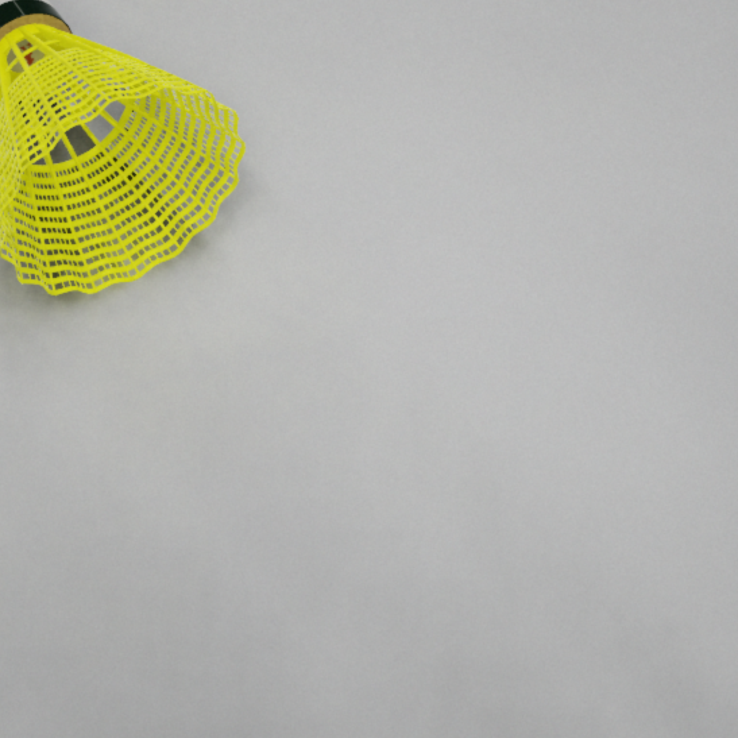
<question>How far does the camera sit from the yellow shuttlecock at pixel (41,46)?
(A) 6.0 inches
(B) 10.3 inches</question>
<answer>B</answer>
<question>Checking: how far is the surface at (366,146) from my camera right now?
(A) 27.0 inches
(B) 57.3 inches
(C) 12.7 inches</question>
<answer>C</answer>
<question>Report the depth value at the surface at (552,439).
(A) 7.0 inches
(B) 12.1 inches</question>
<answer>B</answer>
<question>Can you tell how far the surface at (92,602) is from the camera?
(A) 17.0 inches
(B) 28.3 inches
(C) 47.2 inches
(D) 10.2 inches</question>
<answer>D</answer>
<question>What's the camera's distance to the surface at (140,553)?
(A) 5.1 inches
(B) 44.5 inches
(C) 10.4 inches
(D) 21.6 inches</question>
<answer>C</answer>
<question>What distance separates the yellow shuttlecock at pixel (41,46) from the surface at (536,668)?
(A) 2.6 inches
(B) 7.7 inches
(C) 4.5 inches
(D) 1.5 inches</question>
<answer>B</answer>
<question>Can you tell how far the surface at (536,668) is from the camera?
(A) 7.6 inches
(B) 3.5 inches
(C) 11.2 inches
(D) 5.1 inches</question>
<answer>C</answer>
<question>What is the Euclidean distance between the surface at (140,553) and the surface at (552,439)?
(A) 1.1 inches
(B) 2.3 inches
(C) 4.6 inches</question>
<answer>C</answer>
